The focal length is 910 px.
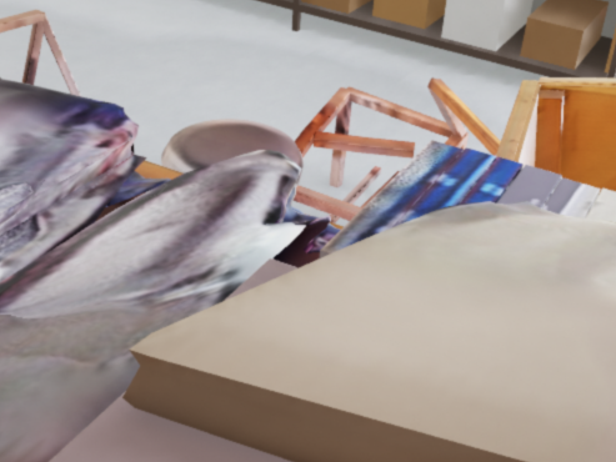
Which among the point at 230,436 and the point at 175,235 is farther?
the point at 175,235

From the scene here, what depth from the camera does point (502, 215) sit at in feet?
1.223

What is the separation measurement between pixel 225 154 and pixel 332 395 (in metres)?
1.577

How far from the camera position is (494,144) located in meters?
1.645

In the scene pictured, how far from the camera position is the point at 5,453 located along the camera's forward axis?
0.329m

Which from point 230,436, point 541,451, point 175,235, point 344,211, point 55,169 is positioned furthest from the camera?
point 344,211

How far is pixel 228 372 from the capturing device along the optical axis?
278mm

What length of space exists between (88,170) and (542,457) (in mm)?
317

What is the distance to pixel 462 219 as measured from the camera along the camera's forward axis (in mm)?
366

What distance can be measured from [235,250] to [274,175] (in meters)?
0.066

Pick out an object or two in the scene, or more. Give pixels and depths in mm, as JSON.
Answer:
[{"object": "small wooden chair", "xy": [336, 103], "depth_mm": 2398}, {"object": "blue box", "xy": [422, 175], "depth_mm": 439}]

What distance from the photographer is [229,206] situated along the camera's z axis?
1.498 feet

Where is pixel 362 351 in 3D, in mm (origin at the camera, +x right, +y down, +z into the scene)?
(17, 38, 286)

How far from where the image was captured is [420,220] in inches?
14.18

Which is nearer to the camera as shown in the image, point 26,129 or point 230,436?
point 230,436

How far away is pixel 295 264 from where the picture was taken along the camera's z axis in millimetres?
493

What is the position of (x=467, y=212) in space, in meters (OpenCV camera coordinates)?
(0.066, -0.007, 0.370)

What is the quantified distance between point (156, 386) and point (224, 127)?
1665mm
